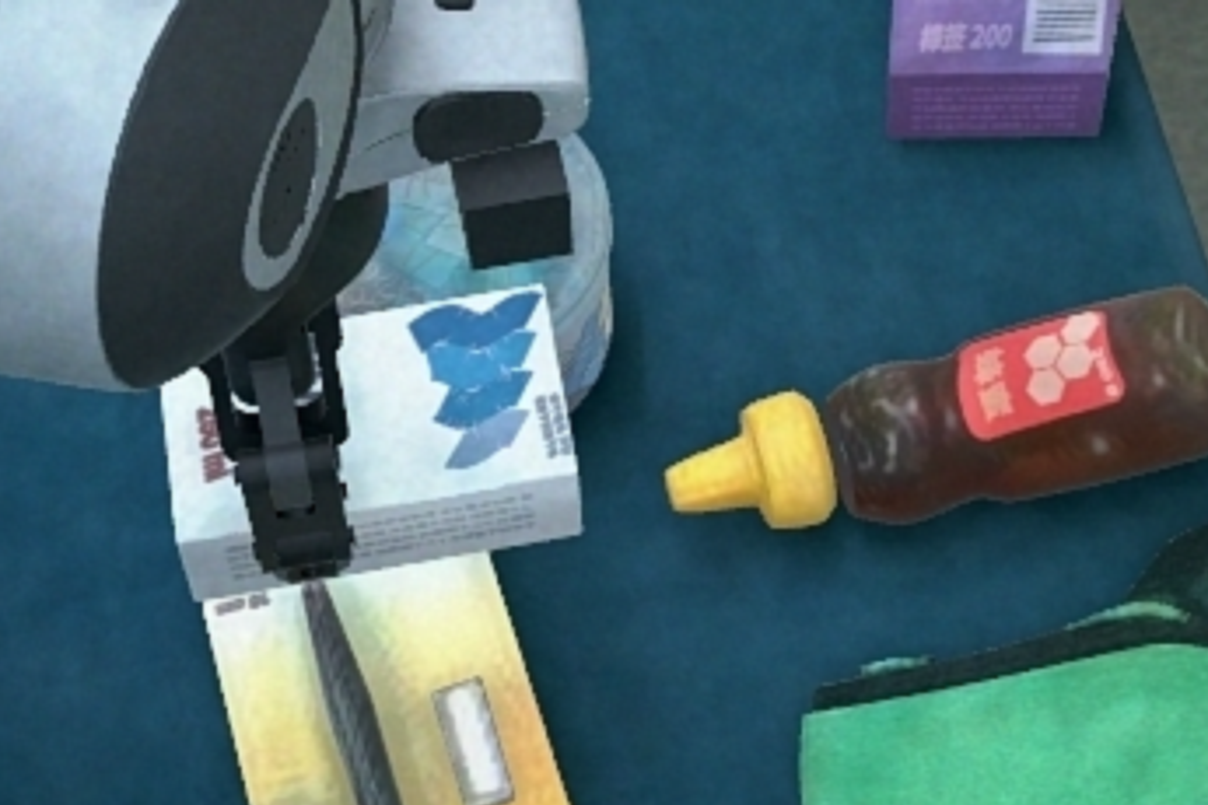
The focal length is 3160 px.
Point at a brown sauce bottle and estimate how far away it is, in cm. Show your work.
Pixel: (1066, 369)
Edge pixels: (1012, 325), (1054, 493)
Span in the image = sqrt((1054 - 1012)**2 + (493 - 325)**2) = 173 px
Physical span ~ 5.3 cm
Depth = focal length * physical span / span in the image = 3160 * 5.3 / 173 = 96.8 cm
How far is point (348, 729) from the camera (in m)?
0.966
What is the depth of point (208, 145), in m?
0.593
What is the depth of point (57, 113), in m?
0.584
